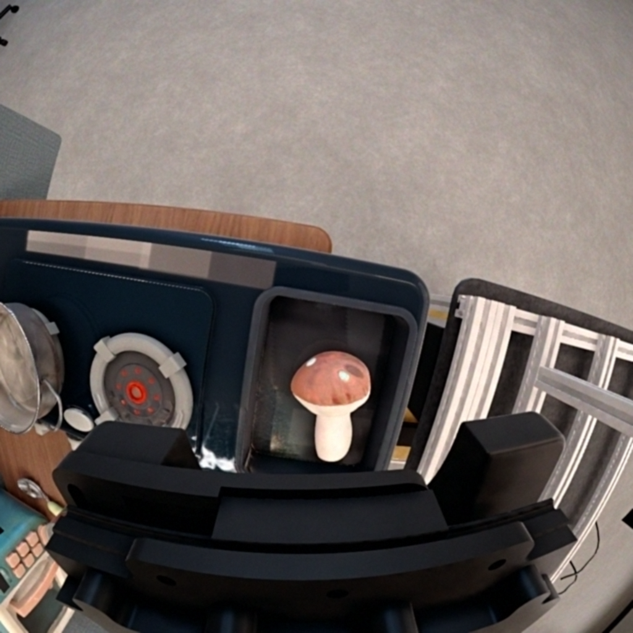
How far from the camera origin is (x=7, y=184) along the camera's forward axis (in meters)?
0.24

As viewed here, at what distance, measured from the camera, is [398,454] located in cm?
80.6

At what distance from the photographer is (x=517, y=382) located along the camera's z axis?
0.28 m

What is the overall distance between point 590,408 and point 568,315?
0.15 metres

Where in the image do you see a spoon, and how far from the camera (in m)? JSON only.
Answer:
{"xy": [34, 492], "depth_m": 0.248}

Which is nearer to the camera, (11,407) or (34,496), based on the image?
(11,407)

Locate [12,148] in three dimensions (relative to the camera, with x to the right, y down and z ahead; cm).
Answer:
(-37.7, -20.8, 23.2)

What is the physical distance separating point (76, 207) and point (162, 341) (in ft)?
0.54

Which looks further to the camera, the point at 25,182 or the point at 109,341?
the point at 25,182

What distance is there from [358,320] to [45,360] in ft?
0.72

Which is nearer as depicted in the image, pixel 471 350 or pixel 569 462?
pixel 471 350

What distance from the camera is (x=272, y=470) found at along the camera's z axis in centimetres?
21.2

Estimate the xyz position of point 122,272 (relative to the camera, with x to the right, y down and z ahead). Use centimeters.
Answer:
(-12.8, -2.9, 18.5)

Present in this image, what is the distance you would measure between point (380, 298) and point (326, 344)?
55 mm

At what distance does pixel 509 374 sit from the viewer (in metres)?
0.28

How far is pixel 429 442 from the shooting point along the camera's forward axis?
26.3cm

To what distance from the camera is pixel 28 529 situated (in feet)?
0.69

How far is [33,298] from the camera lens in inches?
7.16
